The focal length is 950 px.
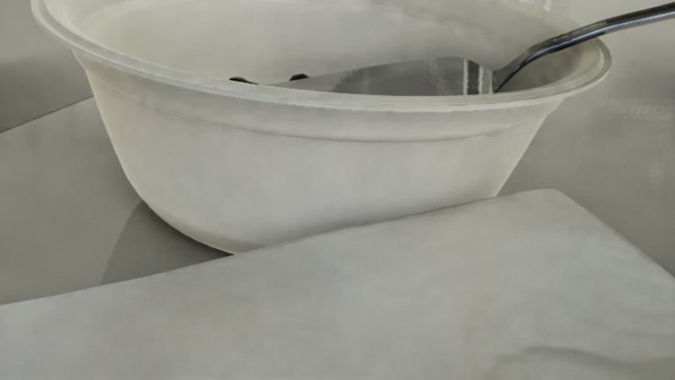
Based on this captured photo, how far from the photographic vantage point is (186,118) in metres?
0.211

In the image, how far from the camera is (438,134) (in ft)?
0.685

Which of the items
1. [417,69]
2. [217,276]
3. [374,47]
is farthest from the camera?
[374,47]

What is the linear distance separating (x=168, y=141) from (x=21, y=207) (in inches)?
2.57

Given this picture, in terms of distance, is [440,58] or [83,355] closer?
[83,355]

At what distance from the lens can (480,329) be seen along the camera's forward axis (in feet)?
0.656

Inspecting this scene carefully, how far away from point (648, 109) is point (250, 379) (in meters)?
0.284

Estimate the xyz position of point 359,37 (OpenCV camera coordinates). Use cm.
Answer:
(0.7, -5.2, 32.5)

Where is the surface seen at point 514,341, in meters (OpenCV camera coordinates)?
(0.037, 0.032, 0.201)

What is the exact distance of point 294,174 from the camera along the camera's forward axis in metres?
0.213

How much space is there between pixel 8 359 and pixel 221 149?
66 mm

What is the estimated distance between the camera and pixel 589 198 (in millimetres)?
306

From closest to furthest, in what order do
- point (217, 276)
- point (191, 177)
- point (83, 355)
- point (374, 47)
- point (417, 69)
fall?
point (83, 355), point (217, 276), point (191, 177), point (417, 69), point (374, 47)

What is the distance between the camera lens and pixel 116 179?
284 mm

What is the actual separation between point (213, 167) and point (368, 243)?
0.039m

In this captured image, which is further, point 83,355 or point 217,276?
point 217,276

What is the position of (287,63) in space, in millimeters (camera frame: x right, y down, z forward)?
(-17, -43, 325)

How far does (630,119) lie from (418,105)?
223 mm

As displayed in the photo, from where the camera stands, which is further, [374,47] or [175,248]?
[374,47]

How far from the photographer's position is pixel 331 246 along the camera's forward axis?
210 mm

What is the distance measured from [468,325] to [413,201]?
0.121 ft

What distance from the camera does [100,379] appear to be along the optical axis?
171 millimetres

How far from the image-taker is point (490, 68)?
0.983 feet
